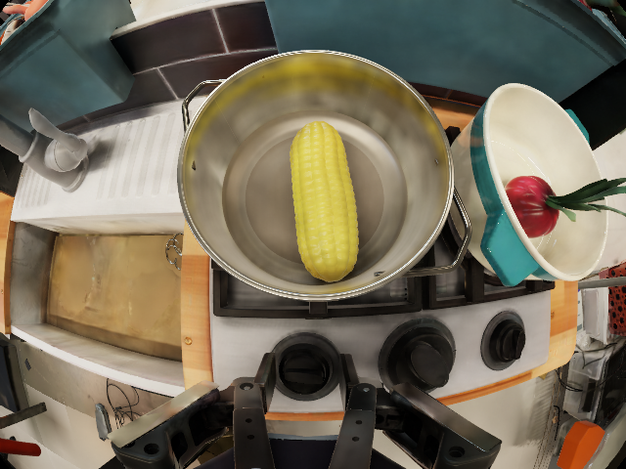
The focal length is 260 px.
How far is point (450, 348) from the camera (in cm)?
15.1
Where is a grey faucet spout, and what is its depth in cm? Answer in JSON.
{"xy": [24, 150], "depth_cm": 12.4}
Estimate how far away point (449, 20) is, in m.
0.098
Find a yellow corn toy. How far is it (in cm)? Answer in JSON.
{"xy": [318, 236], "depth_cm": 12.3}
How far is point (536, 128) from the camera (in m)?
0.141
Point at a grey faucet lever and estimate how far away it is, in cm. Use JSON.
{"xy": [58, 159], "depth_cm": 14.7}
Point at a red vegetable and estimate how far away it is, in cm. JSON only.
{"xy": [535, 203], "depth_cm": 11.9}
